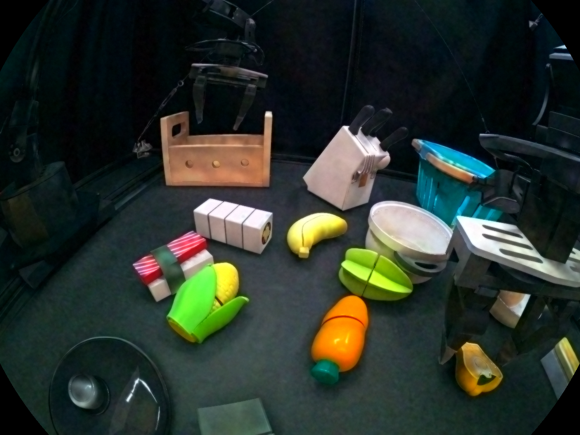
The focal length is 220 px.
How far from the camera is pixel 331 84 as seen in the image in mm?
470

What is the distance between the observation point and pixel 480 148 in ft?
1.610

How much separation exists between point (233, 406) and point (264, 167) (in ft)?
1.197

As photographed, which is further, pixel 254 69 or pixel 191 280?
pixel 254 69

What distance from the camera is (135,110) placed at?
49.9 cm

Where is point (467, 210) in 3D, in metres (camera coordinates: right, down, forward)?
(0.282, -0.011, 0.278)

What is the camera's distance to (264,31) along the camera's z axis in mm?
409

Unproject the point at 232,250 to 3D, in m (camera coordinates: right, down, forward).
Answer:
(-0.068, 0.040, 0.258)

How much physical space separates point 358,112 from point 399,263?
0.433 meters

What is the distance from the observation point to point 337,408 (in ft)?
0.378

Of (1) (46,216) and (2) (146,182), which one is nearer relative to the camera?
(1) (46,216)

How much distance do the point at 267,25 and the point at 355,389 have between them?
2.169 ft

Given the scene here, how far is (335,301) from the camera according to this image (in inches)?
8.10

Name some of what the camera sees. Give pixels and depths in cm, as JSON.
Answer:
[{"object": "toy kitchen knife", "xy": [383, 116], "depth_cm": 28.6}, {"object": "toy star fruit", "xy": [355, 282], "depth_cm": 21.0}, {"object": "wooden toolbox", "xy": [195, 151], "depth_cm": 36.8}]

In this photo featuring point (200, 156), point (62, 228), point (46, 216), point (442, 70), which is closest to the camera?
point (46, 216)

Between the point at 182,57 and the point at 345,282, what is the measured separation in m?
0.643

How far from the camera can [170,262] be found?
182mm

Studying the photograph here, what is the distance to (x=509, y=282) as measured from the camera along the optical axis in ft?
0.238
